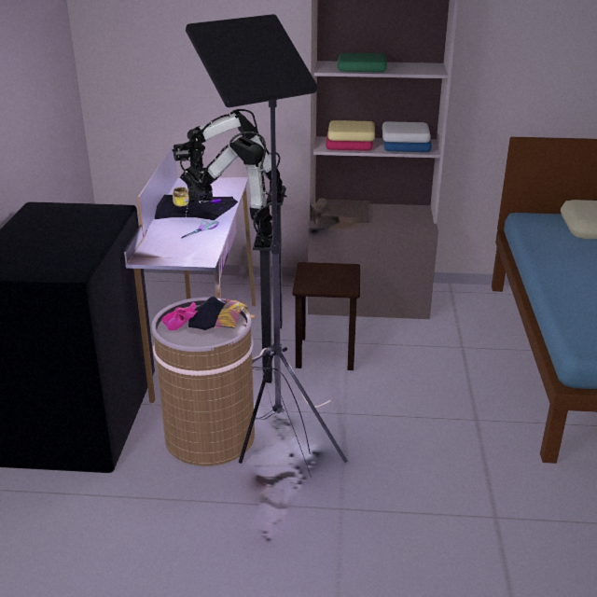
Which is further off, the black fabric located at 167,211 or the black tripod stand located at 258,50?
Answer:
black fabric
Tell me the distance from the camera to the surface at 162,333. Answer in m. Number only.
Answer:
3.09
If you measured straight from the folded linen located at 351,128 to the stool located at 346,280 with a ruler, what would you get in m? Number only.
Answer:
0.82
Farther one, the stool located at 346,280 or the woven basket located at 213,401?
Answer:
stool
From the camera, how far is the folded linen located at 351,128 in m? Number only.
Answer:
3.98
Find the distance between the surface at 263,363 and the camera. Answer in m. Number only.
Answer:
3.71
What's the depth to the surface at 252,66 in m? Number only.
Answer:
2.79
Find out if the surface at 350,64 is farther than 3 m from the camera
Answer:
yes
